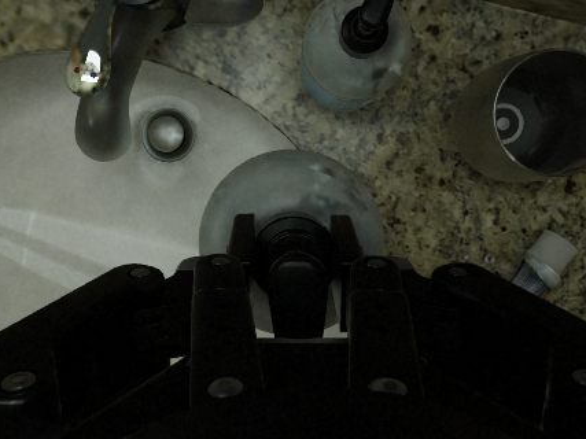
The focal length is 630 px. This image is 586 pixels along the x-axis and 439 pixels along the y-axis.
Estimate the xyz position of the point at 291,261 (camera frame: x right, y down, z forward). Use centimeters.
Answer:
(0.0, 1.0, 15.1)

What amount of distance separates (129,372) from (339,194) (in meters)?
0.091

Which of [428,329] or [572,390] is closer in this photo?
[572,390]

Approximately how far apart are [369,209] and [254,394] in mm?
152

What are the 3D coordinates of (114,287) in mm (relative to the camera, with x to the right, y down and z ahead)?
(-40, 15, 141)

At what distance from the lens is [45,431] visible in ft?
0.359

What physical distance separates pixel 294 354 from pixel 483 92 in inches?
13.16

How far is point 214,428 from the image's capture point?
0.206 feet

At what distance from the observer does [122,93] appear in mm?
423

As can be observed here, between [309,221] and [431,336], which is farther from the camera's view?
[309,221]

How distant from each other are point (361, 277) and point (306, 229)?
0.143 feet

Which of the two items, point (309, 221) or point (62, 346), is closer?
point (62, 346)

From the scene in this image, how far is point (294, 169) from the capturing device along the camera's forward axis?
20.9cm

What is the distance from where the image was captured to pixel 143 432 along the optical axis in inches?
2.65

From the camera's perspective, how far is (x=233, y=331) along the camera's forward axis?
0.116 meters

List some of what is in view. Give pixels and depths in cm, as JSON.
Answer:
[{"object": "tap handle", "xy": [80, 70], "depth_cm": 37.4}, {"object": "metal toothbrush cup", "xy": [538, 118], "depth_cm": 48.7}, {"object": "sink drain stopper", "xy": [166, 140], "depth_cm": 64.5}]

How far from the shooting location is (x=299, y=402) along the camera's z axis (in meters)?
0.064

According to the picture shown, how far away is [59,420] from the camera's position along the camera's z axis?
0.112 metres
